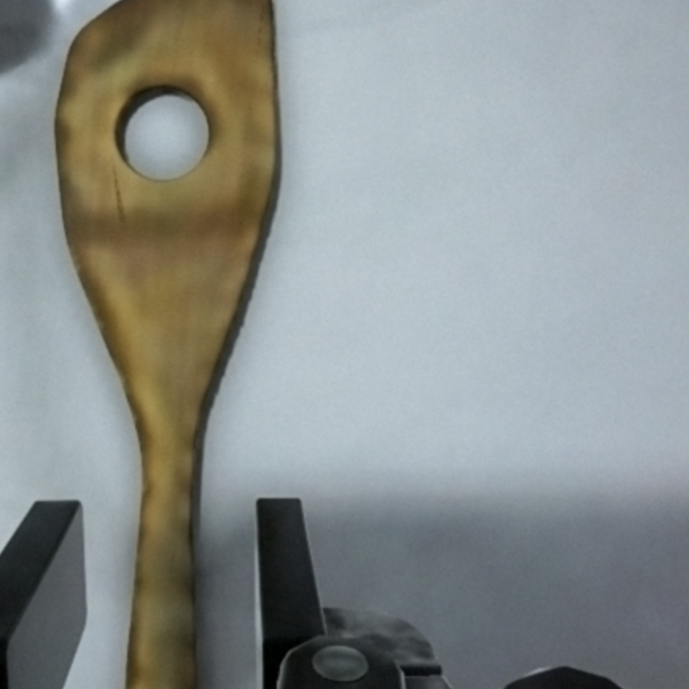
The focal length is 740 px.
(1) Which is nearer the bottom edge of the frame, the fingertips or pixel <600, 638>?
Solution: Pixel <600, 638> is closer to the bottom edge than the fingertips.
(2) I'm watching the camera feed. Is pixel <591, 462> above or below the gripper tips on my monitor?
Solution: Pixel <591, 462> appears above the gripper tips in the 2D image.
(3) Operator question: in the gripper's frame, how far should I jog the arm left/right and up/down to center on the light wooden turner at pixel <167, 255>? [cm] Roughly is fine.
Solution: Move 1 centimeter to the left and 4 centimeters up.
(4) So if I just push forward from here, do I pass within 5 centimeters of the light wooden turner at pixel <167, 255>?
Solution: Yes
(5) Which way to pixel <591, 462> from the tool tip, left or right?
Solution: From what I can see, right.
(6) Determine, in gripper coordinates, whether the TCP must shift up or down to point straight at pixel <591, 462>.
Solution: To aim directly at pixel <591, 462>, the end effector must shift, in its own frame, down.
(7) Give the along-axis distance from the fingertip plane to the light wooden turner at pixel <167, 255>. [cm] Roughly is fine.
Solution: 9 centimeters along the approach axis.
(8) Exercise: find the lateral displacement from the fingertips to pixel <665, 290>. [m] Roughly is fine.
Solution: Approximately 0.13 meters to the right.
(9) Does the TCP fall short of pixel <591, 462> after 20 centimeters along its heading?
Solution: No
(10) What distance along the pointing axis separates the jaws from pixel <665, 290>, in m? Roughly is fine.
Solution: That'd be 0.09 meters.
